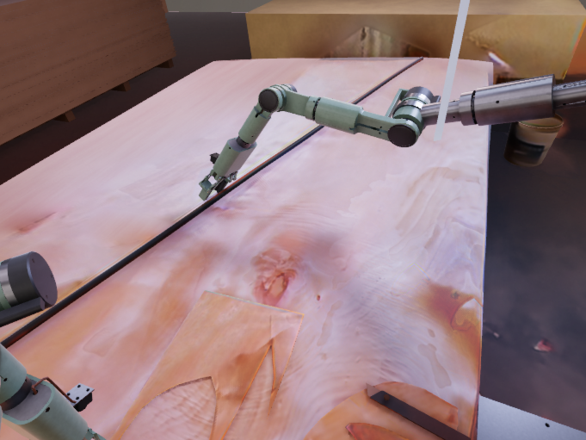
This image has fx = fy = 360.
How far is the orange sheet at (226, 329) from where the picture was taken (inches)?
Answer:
27.6
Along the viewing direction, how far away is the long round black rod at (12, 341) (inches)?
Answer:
28.4
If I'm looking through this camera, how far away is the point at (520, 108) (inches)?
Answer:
24.7
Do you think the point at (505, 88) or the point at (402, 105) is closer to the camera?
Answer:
point at (505, 88)
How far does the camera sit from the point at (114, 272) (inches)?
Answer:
33.2
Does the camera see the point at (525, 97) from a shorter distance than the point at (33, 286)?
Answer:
no
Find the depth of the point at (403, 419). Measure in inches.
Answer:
23.0
